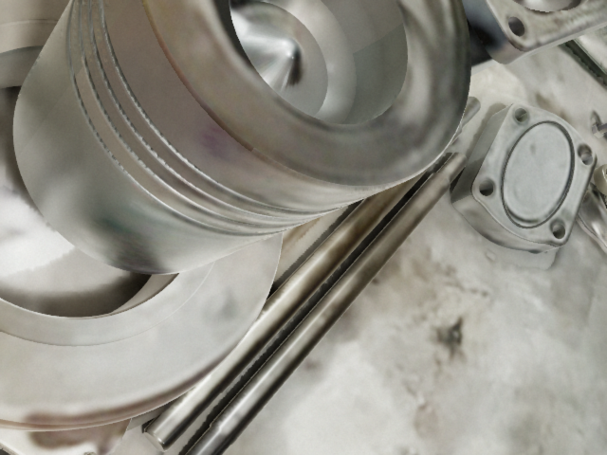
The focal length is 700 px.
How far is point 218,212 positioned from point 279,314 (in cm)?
13.0

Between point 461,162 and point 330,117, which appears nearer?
point 330,117

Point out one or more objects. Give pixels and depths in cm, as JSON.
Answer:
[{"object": "grey cover plate", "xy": [543, 173], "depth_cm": 40.4}, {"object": "long metal rod", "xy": [341, 295], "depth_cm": 32.1}]

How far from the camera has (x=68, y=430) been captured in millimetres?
242

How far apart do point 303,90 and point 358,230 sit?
0.15 m

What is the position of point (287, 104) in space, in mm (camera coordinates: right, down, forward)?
(-3, -27, 154)

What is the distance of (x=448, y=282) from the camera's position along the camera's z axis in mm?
371

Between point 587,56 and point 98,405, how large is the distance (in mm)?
410

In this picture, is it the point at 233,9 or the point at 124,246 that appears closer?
the point at 233,9

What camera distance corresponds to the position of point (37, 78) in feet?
0.69

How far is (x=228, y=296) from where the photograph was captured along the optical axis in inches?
10.45

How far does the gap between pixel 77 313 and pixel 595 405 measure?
11.43 inches

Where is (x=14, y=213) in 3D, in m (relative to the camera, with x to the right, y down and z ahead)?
(-0.110, -0.005, 0.269)

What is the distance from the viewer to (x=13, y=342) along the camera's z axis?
0.22 m

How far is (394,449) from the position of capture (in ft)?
1.07

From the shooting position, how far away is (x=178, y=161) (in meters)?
0.16

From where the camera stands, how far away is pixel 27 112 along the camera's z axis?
0.713 ft

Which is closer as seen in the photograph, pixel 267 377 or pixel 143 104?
pixel 143 104
